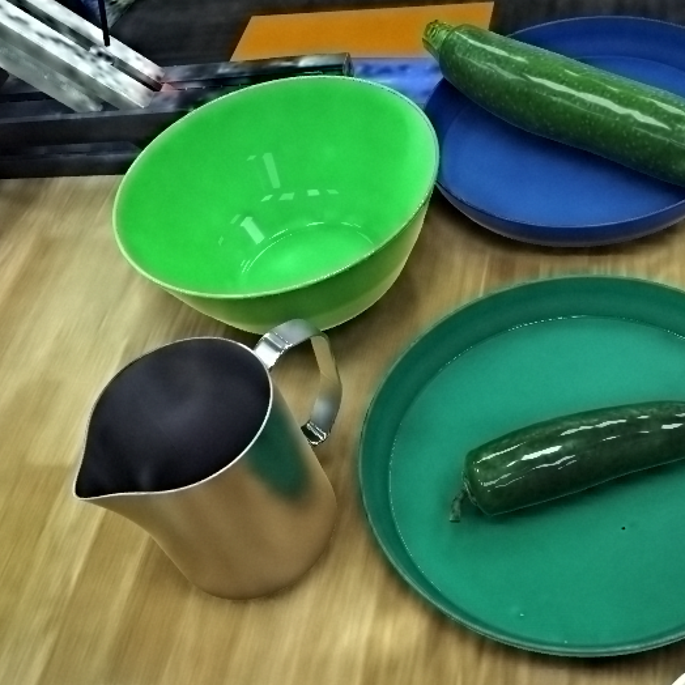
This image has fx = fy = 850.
more distant of the bright green bowl at 211,200 / the dark green vegetable at 615,439 ... the bright green bowl
range to pixel 8,184 ... 59.2 cm
the long green vegetable at 616,109 depth from viewpoint ... 43.8 cm
the metal cup at 217,486 distance from lens ... 29.2 cm
